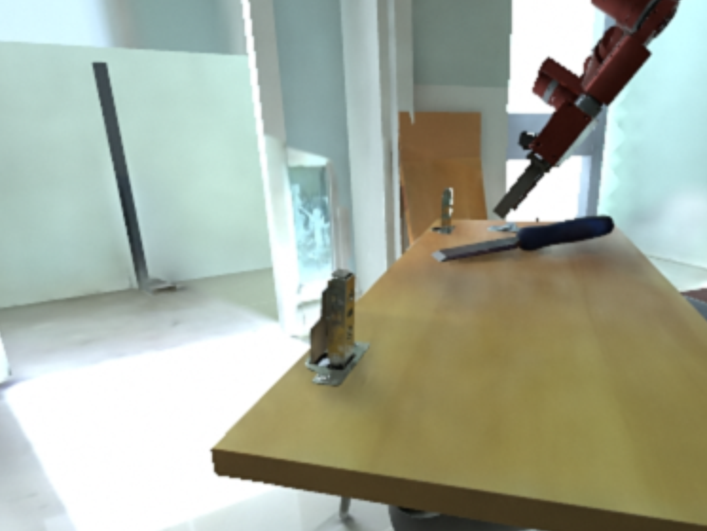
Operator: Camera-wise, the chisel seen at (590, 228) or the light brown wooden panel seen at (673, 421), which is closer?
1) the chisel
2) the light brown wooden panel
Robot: 2) the light brown wooden panel
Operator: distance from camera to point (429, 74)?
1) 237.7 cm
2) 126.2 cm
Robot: 2) 126.2 cm
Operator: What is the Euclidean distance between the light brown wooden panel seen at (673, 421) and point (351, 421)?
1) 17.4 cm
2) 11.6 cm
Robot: 1) 17.4 cm
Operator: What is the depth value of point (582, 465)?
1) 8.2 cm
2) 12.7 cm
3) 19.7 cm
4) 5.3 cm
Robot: 3) 19.7 cm
